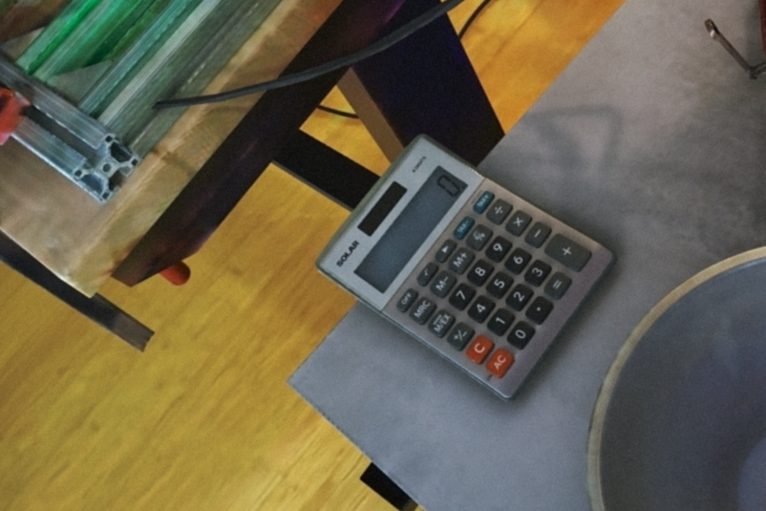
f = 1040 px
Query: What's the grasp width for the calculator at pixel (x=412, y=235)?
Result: 10.2 cm.
